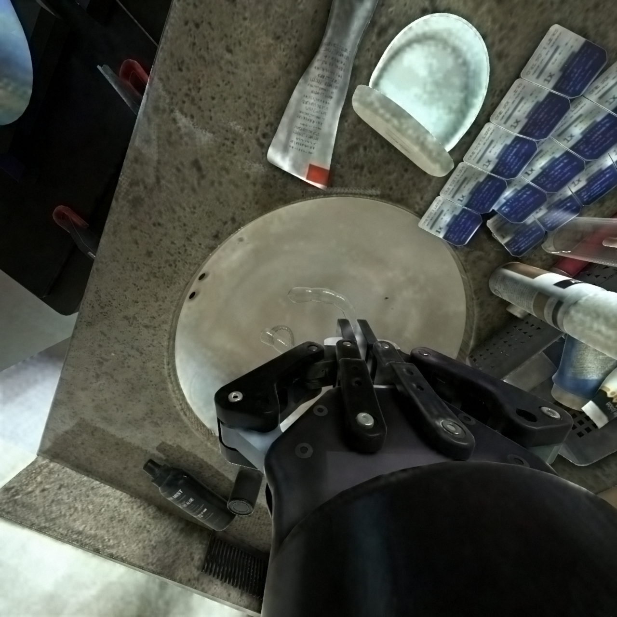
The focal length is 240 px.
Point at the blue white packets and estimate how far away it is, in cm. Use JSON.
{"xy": [516, 115], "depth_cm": 18.0}
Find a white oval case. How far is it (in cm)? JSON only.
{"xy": [411, 113], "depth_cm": 18.8}
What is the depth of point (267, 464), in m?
0.07
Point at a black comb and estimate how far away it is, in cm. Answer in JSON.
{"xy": [227, 538], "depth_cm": 46.6}
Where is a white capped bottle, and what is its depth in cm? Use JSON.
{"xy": [542, 302], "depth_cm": 17.7}
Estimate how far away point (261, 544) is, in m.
0.48
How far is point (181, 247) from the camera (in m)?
0.25
